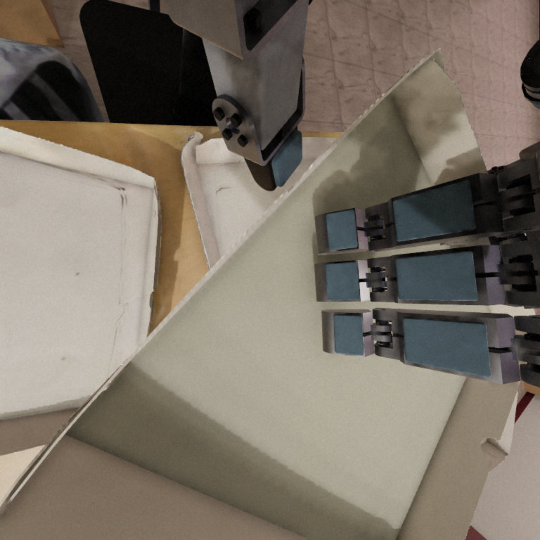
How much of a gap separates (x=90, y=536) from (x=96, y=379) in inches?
11.56

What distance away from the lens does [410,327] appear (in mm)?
104

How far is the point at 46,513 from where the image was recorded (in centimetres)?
7.5

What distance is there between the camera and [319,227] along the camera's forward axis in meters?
0.13

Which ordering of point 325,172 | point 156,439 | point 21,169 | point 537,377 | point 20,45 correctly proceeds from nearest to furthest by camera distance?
point 537,377, point 156,439, point 325,172, point 21,169, point 20,45

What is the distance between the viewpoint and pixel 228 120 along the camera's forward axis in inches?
3.10

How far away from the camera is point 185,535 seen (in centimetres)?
10.6

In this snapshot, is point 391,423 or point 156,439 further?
point 391,423

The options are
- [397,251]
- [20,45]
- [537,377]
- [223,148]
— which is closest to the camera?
[537,377]

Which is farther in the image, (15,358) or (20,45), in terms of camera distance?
(20,45)

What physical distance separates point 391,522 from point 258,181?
1.156 feet

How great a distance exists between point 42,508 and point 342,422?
184 mm

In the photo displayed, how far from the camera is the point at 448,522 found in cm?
20.8

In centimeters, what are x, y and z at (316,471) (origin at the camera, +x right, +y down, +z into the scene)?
(3.7, 16.3, 16.8)

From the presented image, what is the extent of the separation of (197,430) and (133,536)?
43mm

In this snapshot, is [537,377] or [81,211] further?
[81,211]

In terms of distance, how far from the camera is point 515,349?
0.285 feet

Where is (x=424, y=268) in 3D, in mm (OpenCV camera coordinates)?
(76, -1, 103)

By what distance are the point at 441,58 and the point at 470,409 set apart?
36.1 cm

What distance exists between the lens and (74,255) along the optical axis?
0.926 ft

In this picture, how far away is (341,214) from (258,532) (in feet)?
0.70

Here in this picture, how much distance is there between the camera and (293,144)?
0.316 feet

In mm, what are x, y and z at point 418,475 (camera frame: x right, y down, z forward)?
(166, 230, 232)
